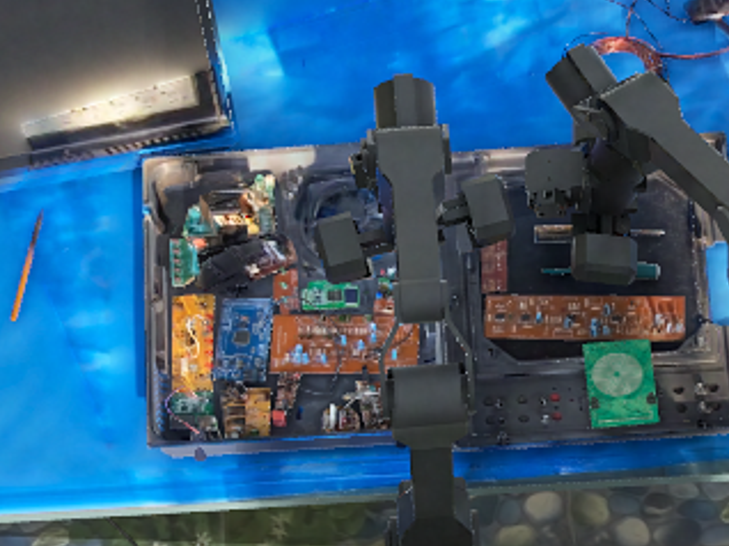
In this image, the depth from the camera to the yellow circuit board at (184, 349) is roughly 4.45 meters.
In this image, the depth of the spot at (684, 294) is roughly 4.47 meters.
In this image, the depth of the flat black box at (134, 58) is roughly 4.62 meters.
